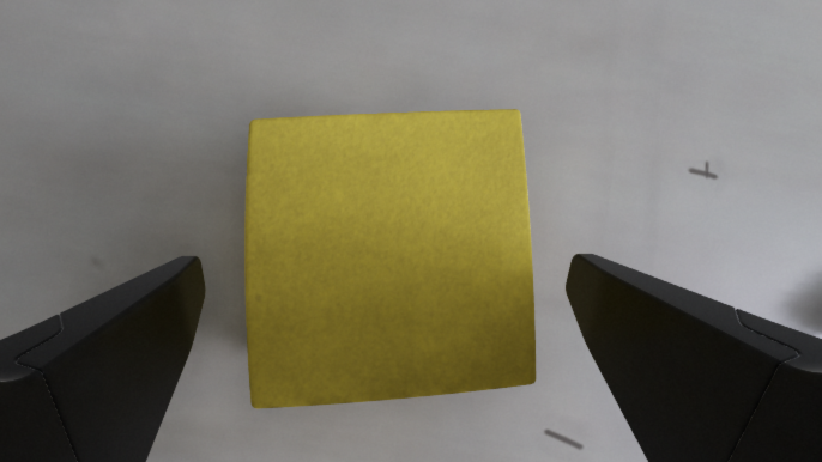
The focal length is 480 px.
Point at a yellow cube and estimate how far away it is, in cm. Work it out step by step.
Pixel: (399, 283)
Edges: (380, 112), (394, 399)
Span in the image = sqrt((394 - 380)^2 + (399 - 112)^2) = 287 px
Physical span ≈ 6.0 cm
Distance = focal length * physical span / span in the image = 480 * 6.0 / 287 = 10.0 cm
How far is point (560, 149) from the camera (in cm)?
16.6
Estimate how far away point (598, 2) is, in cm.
16.9
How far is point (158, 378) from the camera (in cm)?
9.1
